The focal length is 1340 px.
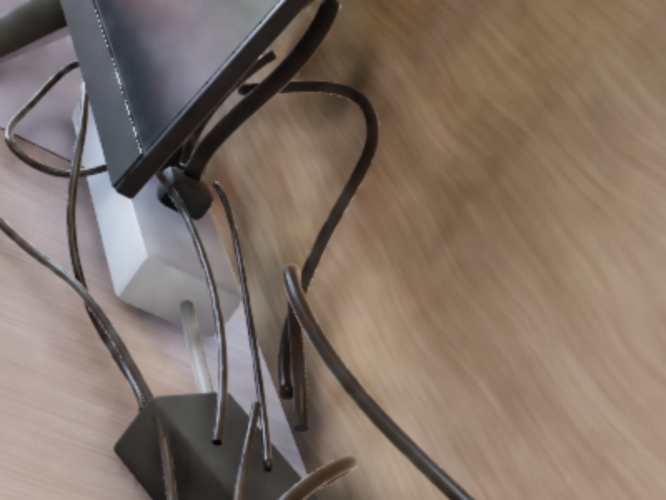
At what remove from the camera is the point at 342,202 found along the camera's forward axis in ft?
2.04

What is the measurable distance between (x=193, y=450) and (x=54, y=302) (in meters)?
0.12

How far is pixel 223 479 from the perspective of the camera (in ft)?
1.58

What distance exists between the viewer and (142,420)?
0.50m

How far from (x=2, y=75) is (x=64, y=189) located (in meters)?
0.10

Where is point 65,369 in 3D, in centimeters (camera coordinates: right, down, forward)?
(-10.5, 4.7, 53.5)

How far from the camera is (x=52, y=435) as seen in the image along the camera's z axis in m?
0.49

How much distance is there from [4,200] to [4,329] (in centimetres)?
10.5

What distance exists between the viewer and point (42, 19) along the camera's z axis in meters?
0.76

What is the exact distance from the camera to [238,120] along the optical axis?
63.3 cm

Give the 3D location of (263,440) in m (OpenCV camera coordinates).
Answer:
(-0.027, 0.074, 0.517)

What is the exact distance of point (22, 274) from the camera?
575 mm

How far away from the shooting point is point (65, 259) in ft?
2.00

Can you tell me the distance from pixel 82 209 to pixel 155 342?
9.8 cm

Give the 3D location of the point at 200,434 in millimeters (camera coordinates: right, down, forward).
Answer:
(-49, 68, 496)

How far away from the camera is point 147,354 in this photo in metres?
0.59
